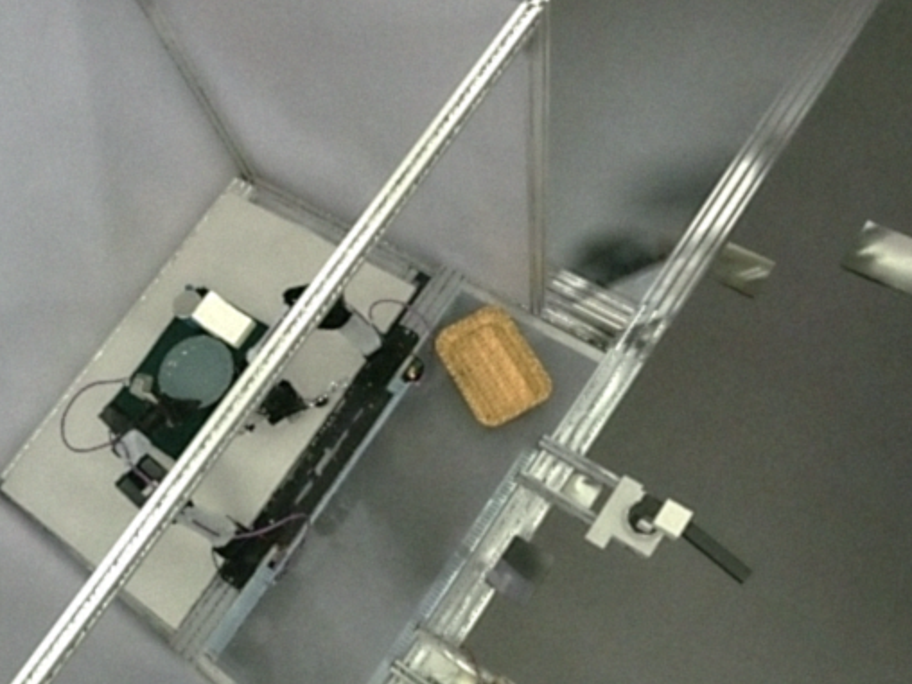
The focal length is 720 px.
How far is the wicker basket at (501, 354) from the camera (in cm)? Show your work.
True size: about 20.5 cm
Edge pixels: (457, 386), (527, 344)
Size in pixels = sqrt((527 - 457)^2 + (386 - 344)^2) = 82 px
Distance from the camera = focal length * true size / size in pixels = 720 * 20.5 / 82 = 180.0 cm
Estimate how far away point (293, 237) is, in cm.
211.8
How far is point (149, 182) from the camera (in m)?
1.990
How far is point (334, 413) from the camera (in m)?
1.922
